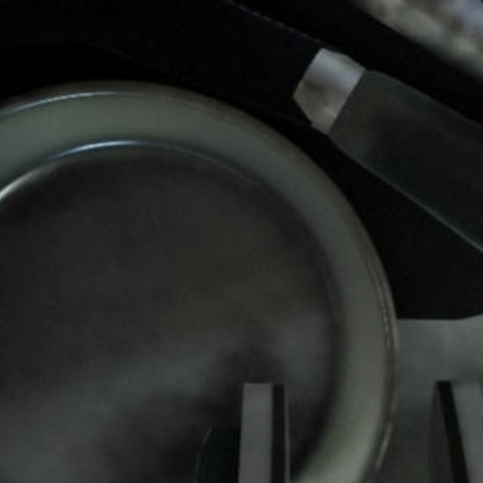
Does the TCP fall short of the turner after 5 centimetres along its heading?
No.
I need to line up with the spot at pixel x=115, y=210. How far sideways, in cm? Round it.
left by 5
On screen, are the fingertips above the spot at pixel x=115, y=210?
No.
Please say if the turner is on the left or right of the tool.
right
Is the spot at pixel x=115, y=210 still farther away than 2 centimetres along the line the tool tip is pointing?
Yes.
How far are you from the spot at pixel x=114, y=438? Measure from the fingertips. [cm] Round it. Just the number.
5
